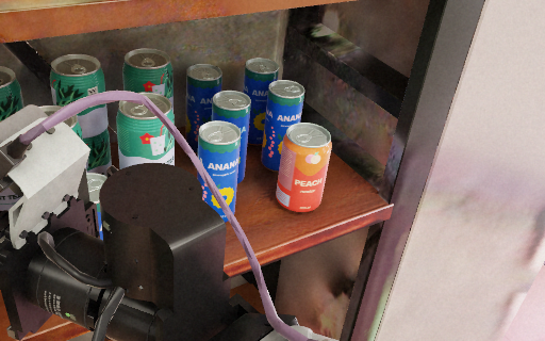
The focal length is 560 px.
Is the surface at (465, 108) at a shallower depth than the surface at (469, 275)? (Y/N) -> Y
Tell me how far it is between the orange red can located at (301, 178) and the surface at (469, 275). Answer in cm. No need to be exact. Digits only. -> 58
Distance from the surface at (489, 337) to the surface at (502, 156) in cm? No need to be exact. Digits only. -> 71
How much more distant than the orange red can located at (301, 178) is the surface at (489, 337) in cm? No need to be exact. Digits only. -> 71
